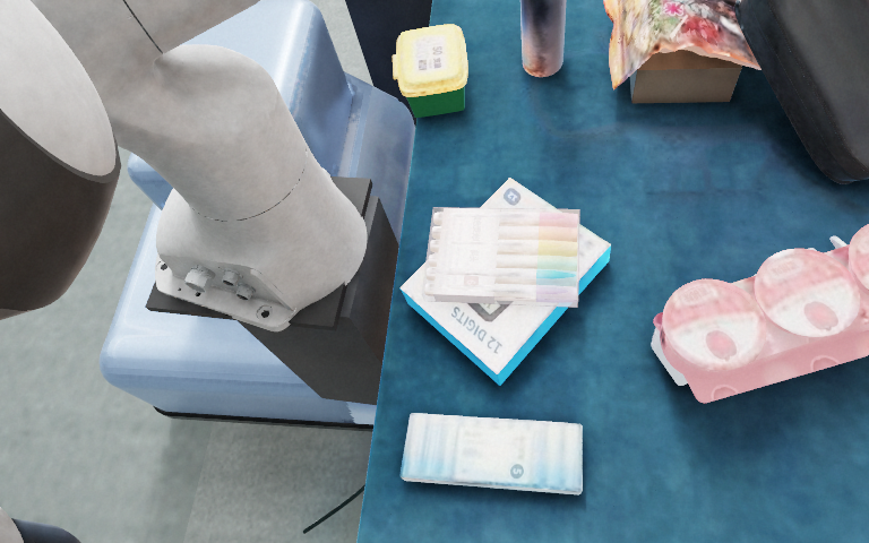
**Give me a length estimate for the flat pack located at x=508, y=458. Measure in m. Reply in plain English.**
Estimated 0.144 metres.

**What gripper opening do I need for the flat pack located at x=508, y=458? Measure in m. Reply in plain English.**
Approximately 0.055 metres.

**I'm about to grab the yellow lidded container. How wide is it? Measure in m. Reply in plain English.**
That'd be about 0.081 metres.

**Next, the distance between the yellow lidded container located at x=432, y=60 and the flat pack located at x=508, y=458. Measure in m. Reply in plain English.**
About 0.411 metres.

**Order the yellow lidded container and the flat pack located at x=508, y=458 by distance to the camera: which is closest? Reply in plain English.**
Looks like the flat pack.

